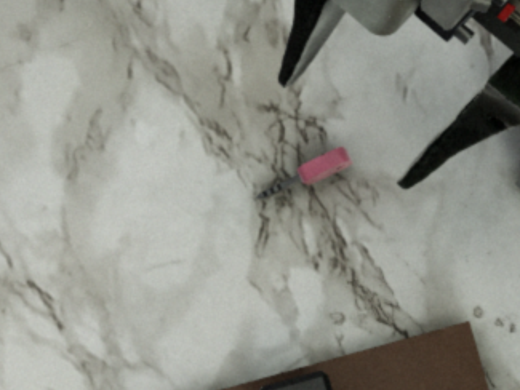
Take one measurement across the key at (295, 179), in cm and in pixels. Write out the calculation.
Physical size ≈ 5.2 cm
Opposite edges: (257, 199), (348, 153)
Size in pixels = √((348 - 257)² + (199 - 153)²) = 102 px
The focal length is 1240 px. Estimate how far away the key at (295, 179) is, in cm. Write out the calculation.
Depth = focal length × physical size / size in pixels = 1240 × 5.2 / 102 = 63.2 cm
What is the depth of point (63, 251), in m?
0.635
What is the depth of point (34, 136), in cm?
63.9
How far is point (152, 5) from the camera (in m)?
0.647
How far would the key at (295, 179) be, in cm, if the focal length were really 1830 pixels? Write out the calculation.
Depth = focal length × physical size / size in pixels = 1830 × 5.2 / 102 = 93.3 cm
